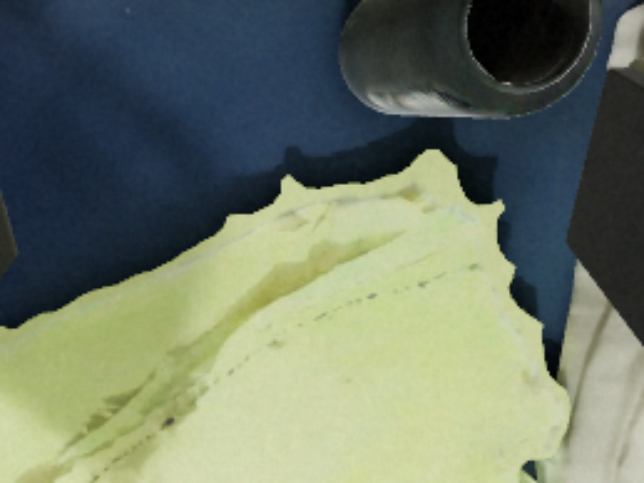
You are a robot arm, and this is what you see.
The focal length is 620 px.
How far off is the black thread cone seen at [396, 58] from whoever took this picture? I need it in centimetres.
About 19.4 cm.
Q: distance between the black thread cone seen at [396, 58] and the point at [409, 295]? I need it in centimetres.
Approximately 12.1 cm.
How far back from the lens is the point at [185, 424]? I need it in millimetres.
I'd estimate 282 mm.
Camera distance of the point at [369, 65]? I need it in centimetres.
Depth: 22.4 cm.
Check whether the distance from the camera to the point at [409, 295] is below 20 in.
yes
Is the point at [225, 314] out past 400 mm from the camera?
no
